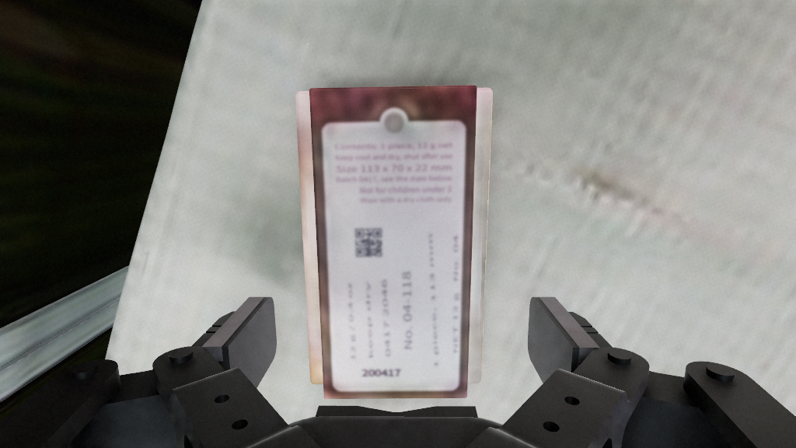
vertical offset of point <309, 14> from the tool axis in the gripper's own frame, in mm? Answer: 104 millimeters up
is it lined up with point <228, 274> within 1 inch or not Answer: no
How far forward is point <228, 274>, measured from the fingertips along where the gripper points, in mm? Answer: 26 millimeters
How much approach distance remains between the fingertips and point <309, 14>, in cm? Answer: 2.6 centimeters
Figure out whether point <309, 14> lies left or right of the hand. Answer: left
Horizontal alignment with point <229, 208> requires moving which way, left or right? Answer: left
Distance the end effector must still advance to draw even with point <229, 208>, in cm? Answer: 2.6 centimeters
